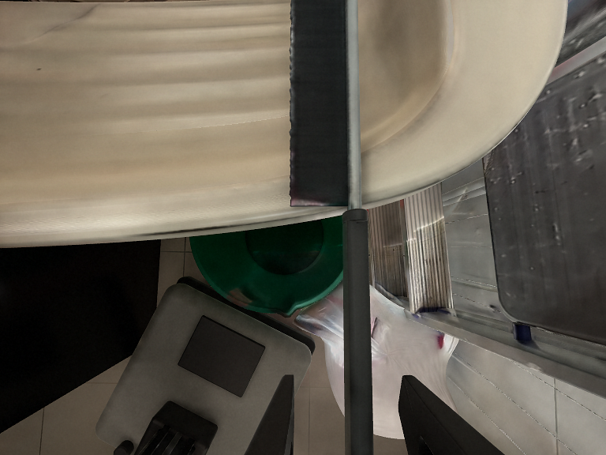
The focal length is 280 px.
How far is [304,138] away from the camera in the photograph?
0.096 m

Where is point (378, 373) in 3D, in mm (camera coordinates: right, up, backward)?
(155, -299, -576)

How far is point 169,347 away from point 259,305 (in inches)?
13.56

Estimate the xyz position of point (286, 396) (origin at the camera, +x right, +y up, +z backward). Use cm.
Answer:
(-0.4, -4.3, -7.1)

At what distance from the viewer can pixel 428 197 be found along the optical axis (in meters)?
0.575

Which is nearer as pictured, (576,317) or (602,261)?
(602,261)

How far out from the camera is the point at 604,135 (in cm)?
24.8

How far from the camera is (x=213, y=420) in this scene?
0.764 meters

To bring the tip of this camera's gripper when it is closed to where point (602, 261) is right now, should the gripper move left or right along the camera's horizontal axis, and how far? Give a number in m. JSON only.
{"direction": "right", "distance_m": 0.257}

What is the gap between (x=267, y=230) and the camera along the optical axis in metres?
0.994

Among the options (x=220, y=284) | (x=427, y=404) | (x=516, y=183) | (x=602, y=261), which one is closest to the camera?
(x=427, y=404)

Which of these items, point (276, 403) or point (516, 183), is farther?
point (516, 183)

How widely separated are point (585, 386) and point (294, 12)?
1.197 feet

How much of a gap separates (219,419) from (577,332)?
0.813m

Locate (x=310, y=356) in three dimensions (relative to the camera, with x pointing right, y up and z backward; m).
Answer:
(0.021, -0.370, -0.804)

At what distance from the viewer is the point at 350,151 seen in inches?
3.73

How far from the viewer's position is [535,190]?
307 millimetres

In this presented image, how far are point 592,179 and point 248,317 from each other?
775 millimetres

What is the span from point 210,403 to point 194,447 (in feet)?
0.342

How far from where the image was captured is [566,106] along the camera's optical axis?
27.6cm

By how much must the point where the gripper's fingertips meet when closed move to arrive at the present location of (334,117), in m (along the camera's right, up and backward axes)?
(-0.002, 0.088, -0.011)

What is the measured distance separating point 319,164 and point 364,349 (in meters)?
0.060

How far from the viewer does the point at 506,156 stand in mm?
339

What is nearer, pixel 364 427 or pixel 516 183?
pixel 364 427

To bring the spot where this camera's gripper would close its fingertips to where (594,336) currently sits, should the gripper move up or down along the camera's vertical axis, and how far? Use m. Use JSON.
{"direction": "down", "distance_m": 0.052}

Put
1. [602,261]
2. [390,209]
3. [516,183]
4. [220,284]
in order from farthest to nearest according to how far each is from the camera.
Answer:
[390,209]
[220,284]
[516,183]
[602,261]

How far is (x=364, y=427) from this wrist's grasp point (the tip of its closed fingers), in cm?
1.0
